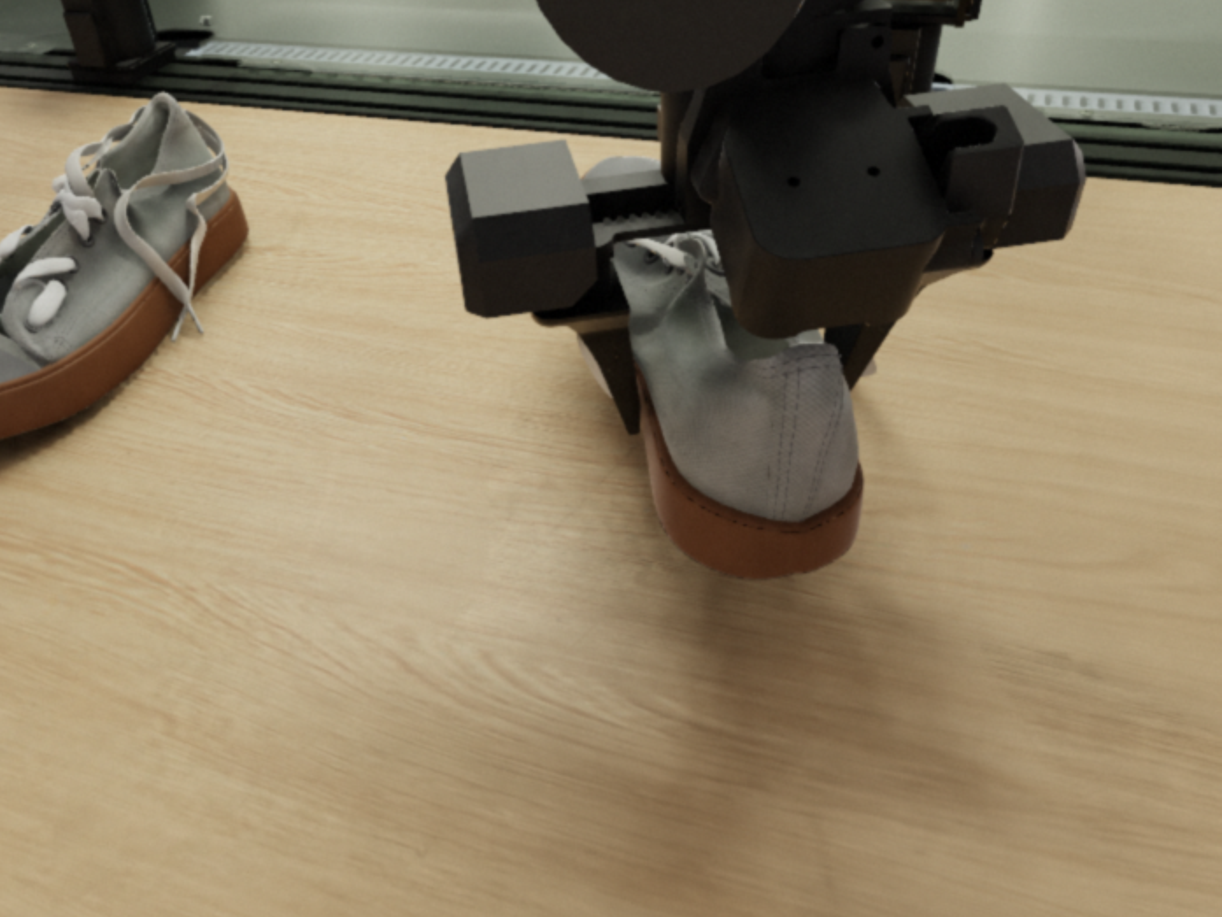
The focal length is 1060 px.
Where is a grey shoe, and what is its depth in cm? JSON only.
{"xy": [7, 358], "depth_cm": 47.1}
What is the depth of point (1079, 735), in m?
0.332
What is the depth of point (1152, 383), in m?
0.470
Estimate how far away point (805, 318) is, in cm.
26.8
